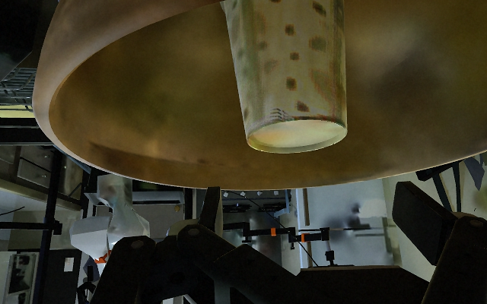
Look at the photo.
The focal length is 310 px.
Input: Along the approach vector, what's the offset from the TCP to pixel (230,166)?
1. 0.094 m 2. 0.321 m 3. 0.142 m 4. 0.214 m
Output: 3
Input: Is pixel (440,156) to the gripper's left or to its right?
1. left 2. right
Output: 2
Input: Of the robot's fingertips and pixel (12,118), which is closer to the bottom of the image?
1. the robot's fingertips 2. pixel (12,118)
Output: 1
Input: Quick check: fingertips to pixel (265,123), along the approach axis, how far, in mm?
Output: 12 mm
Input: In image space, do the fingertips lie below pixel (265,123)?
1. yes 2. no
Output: 1
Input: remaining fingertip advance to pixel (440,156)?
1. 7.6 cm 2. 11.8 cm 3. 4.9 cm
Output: 1
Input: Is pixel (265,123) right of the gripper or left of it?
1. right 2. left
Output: 2
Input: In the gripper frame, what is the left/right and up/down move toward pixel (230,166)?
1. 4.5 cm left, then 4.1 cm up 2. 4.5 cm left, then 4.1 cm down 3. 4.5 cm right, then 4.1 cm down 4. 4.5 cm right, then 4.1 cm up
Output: 2
